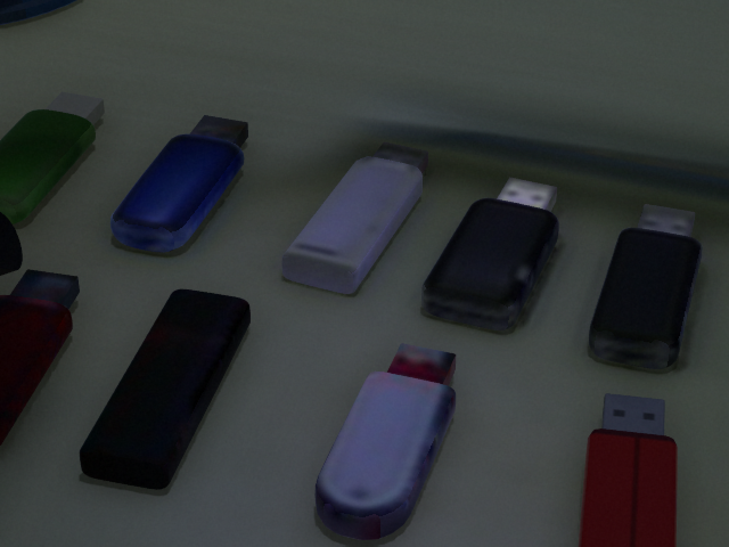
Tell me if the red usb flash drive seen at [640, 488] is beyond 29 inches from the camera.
No
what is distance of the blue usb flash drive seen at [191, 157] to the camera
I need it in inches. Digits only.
15.4
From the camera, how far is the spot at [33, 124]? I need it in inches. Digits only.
15.9
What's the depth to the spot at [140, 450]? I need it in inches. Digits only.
12.1
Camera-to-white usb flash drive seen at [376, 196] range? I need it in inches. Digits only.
14.9
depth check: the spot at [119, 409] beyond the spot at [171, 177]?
No
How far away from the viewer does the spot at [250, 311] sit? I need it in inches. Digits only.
13.6
